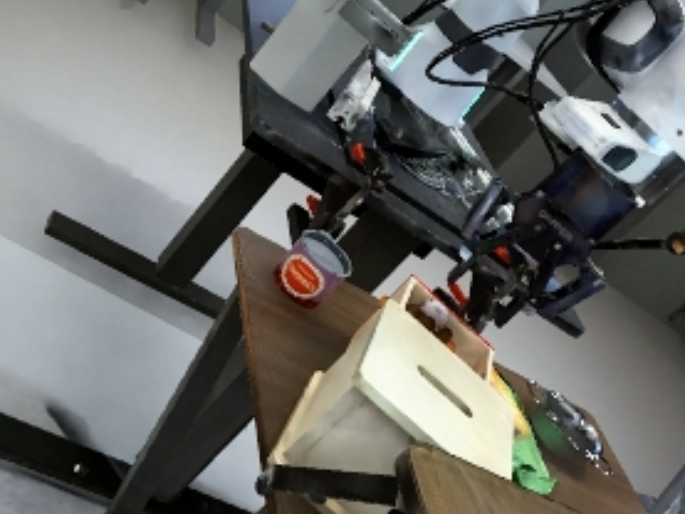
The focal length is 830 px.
1. Which has more distance from the camera: the tin can near 312,275 or the spot at 357,411? Answer in a sentence.
For the spot at 357,411 versus the tin can near 312,275, the deeper object is the tin can near 312,275.
2. Any idea how far the tin can near 312,275 is from the silver pot lid near 565,413? Roughly is fine. Answer in a sentence.
Measured in 3D, the distance from the tin can near 312,275 to the silver pot lid near 565,413 is 16 inches.
3. Distance of the spot at 631,147 from camera < 34 inches?
Yes.
4. Distance of the silver pot lid near 565,413 from the lens? Roughly is fine. Answer in a sentence.
The silver pot lid near 565,413 sits 41 inches from the camera.
5. What's the depth of the spot at 122,500 in this frame? Roughly is fine. Answer in a sentence.
The depth of the spot at 122,500 is 33 inches.
6. What's the range from the camera to the spot at 144,436? Roughly is fine. Answer in a sentence.
The depth of the spot at 144,436 is 64 inches.
7. For this image, determine the depth of the spot at 572,189. Roughly is fine. Answer in a sentence.
The spot at 572,189 sits 28 inches from the camera.
